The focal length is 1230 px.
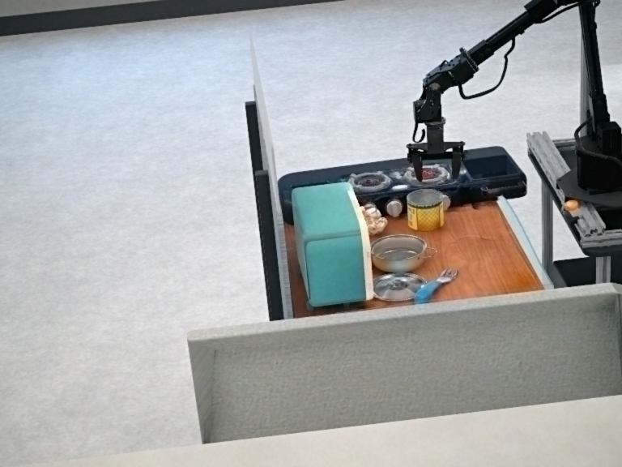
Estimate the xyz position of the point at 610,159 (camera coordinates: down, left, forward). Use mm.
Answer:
(-127, -512, 2104)

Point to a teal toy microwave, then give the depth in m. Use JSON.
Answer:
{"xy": [349, 265], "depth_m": 1.944}

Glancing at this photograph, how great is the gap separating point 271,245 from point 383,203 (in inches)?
10.85

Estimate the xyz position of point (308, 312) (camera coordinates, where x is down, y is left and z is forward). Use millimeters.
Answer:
(129, 5, 2007)

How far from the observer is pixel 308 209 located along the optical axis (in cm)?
199.8

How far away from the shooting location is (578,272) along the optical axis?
2514 mm

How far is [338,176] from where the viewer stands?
240.7 centimetres

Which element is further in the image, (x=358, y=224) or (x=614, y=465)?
(x=358, y=224)

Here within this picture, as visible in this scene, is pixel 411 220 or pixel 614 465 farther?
pixel 411 220

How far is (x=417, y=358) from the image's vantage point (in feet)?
6.021

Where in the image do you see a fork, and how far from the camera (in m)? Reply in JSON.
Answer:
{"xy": [423, 297], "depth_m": 1.989}

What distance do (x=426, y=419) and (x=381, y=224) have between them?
64.6 cm

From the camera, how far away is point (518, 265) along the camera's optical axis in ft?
6.870

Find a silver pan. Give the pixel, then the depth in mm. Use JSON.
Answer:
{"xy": [396, 260], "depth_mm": 2085}

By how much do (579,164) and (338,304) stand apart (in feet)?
1.697

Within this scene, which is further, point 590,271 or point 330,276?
point 590,271

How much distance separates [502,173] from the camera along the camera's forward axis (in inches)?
95.70

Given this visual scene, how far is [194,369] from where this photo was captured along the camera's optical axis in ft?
5.801

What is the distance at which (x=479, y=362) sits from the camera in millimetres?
1847

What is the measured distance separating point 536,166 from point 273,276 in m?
0.618
